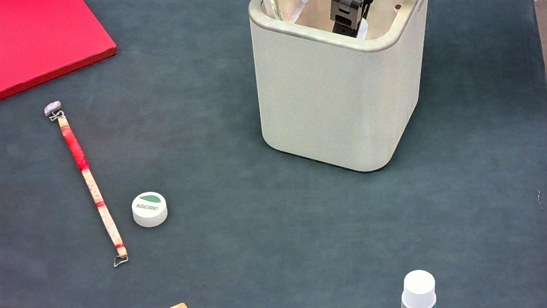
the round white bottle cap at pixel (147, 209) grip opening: 3 centimeters
